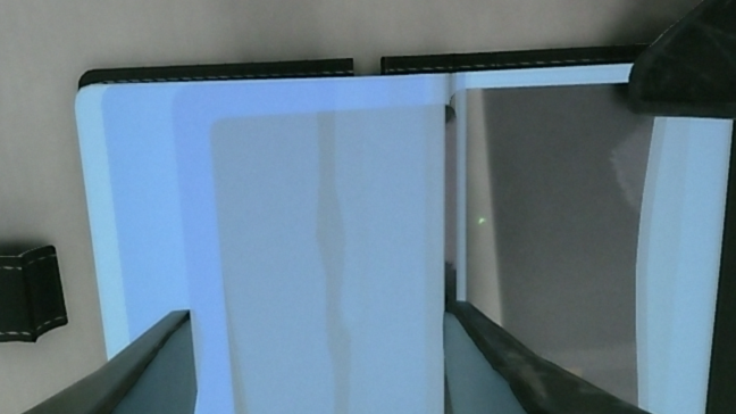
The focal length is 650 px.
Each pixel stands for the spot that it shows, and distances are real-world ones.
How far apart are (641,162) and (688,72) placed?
23 mm

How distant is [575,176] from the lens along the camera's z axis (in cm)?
15.1

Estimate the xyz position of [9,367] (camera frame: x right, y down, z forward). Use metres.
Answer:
(-0.093, 0.042, 0.163)

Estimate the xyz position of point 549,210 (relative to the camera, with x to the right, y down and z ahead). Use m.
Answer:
(0.042, 0.001, 0.153)

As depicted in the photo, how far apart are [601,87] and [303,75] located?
6.6 cm

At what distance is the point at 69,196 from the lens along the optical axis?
154mm

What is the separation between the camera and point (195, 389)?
142mm

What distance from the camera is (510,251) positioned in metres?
0.154

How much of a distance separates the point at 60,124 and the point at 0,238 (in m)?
0.033

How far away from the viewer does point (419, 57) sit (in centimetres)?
15.0

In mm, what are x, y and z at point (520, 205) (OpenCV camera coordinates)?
(35, 0, 152)

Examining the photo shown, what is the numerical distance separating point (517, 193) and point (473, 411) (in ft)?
0.174

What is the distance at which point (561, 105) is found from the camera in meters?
0.148

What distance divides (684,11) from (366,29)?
0.073 meters

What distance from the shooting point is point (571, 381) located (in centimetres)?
9.7

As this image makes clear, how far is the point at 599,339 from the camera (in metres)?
0.160

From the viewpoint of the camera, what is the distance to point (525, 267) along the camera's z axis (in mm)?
155
